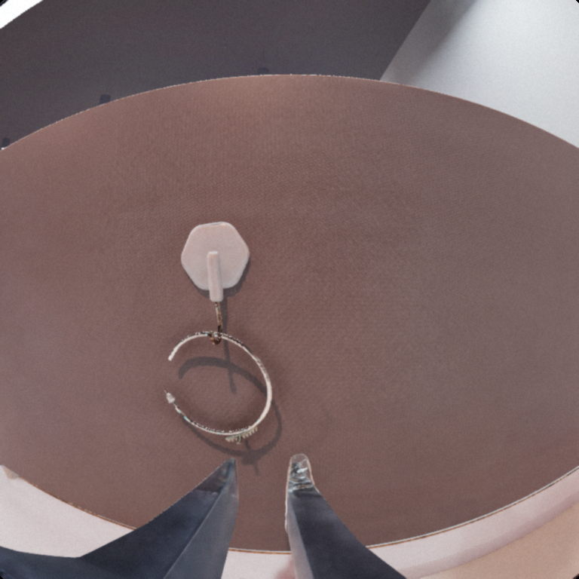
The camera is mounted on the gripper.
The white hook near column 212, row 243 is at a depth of 118 mm.
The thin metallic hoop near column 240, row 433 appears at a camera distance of 122 mm.
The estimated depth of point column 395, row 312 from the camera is 126 mm.
